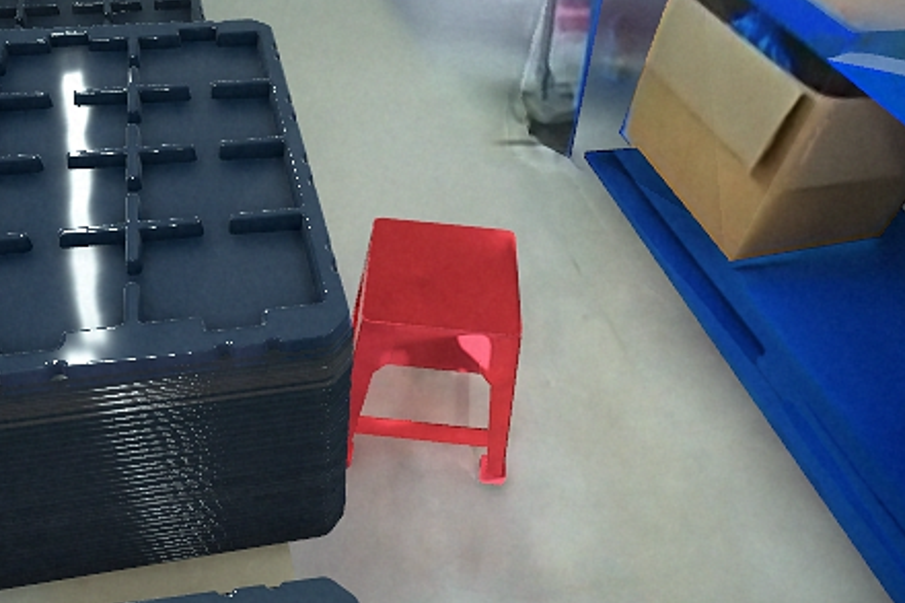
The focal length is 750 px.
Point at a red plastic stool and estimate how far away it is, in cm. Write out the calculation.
Location: (461, 289)
Edges: (425, 440), (447, 224)
Size in pixels = √((447 - 425)² + (440 - 224)²) = 217 px
Physical size ≈ 40.7 cm
Distance from the camera = focal length · physical size / size in pixels = 750 · 40.7 / 217 = 140.7 cm
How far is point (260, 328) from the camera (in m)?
0.41
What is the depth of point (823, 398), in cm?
155.9
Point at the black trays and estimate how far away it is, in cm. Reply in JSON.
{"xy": [313, 505], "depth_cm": 52.9}
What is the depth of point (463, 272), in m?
1.33
